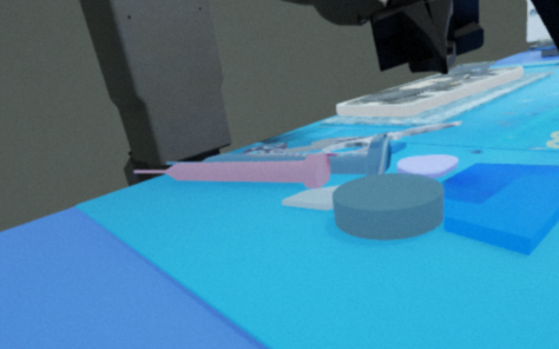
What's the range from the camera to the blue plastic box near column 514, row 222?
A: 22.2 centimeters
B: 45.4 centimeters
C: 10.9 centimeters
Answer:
C
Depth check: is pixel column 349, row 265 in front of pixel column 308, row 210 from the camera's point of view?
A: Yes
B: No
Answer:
A
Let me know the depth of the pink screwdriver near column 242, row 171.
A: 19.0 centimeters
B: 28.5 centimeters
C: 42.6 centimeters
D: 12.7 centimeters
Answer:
A
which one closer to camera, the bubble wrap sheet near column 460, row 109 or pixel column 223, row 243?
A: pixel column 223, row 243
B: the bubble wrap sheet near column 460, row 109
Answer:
A
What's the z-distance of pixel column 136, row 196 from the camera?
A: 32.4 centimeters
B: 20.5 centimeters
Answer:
B
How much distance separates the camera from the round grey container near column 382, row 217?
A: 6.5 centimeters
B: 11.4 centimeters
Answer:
B
